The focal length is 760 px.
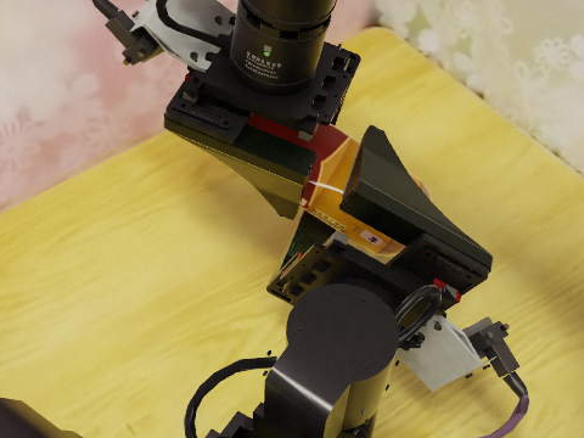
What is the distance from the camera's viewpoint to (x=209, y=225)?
2.313 ft

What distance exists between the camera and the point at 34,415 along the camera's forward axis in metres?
0.231

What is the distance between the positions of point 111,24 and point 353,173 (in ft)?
0.607

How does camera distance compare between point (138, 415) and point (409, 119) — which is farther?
point (409, 119)

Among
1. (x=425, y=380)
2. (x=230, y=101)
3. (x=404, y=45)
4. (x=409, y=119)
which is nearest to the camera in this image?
(x=230, y=101)

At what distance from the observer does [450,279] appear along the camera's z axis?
0.491 metres

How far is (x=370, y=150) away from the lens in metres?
0.507

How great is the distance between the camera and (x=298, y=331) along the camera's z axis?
1.255 feet

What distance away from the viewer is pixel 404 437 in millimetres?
588

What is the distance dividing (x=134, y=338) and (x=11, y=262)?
0.461ft

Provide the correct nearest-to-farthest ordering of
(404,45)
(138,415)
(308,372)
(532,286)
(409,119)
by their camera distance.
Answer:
1. (308,372)
2. (138,415)
3. (532,286)
4. (409,119)
5. (404,45)

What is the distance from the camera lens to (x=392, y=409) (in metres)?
0.601

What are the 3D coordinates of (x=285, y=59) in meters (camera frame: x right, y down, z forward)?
(-0.004, -0.096, 0.460)

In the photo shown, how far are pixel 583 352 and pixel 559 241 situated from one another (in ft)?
0.369

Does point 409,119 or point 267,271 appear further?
point 409,119

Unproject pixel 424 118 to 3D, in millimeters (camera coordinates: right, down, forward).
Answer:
(137, -104, 798)

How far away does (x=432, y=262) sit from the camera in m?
0.484

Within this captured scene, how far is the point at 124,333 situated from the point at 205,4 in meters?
0.281

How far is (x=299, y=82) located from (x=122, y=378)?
287 millimetres

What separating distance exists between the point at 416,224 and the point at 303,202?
0.339 ft

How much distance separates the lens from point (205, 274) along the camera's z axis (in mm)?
672

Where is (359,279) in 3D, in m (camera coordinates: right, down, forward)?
(0.043, 0.038, 0.488)

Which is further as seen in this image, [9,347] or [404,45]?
[404,45]
